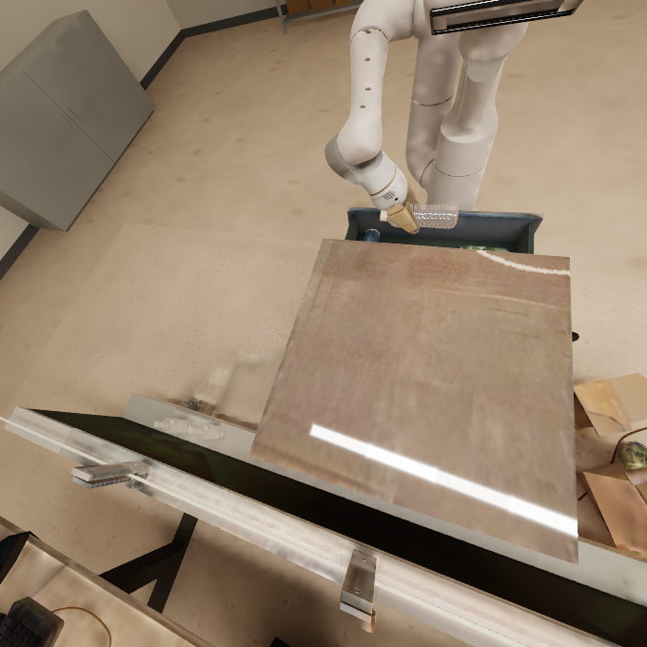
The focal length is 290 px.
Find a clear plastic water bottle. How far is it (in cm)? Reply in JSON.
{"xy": [439, 211], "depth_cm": 72.1}
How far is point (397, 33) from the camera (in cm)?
68.2
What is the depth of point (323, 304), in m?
0.766
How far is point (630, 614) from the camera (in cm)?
58.9
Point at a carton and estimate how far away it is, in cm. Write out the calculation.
Position in the image: (617, 406)
Edges: (626, 374), (635, 422)
Apparent span = √((635 − 626)² + (422 − 374)²) = 49 px
Real span ≈ 15.1 cm
Distance = focal length × real span ÷ apparent span = 290 × 15.1 ÷ 49 = 89.4 cm
